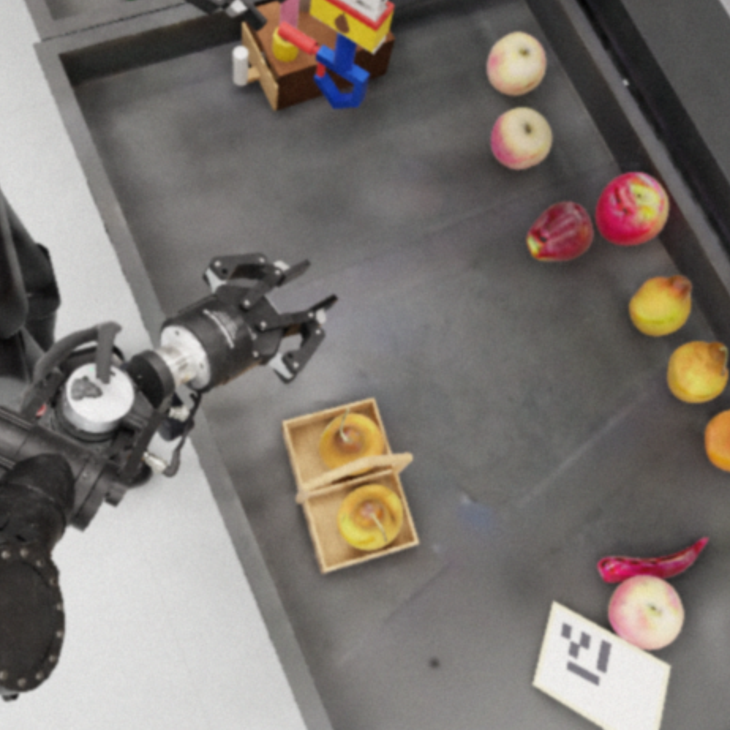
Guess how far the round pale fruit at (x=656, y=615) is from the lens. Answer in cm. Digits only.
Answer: 94.7
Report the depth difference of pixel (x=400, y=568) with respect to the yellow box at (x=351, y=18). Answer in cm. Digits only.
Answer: 19.5
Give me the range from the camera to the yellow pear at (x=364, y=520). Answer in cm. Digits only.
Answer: 91.2
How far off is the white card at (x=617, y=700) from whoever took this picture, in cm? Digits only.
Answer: 93.2
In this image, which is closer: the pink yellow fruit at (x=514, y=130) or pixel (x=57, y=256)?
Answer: pink yellow fruit at (x=514, y=130)
